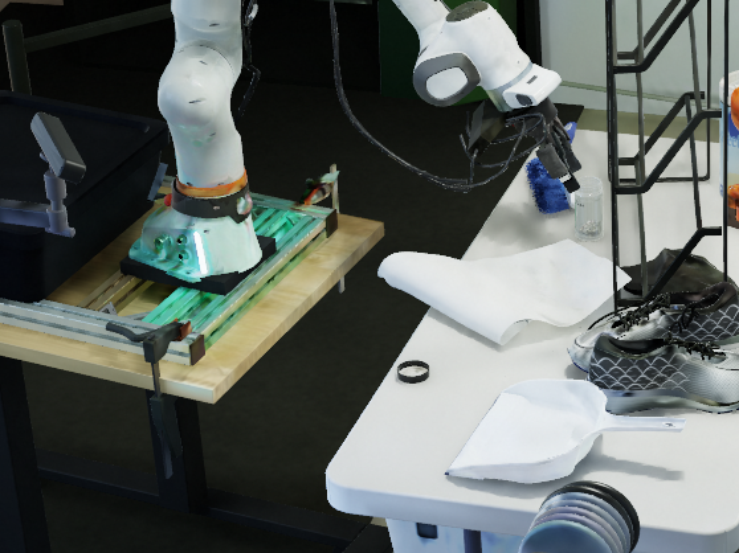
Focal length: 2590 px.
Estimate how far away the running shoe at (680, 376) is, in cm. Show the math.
Physical span ≈ 10.5 cm
Edges: (680, 408), (681, 340)
Span in pixels = sqrt((681 - 680)^2 + (408 - 340)^2) = 68 px
Distance = focal length * physical span / span in pixels = 2590 * 10.5 / 68 = 399.9 cm
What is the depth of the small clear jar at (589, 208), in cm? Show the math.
Physical span ≈ 10.7 cm
Edges: (589, 176), (589, 240)
Span in pixels = 240 - 176 = 64 px
Distance = focal length * physical span / span in pixels = 2590 * 10.7 / 64 = 433.0 cm
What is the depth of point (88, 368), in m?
4.231
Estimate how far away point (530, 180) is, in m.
4.524
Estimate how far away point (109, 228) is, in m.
4.471
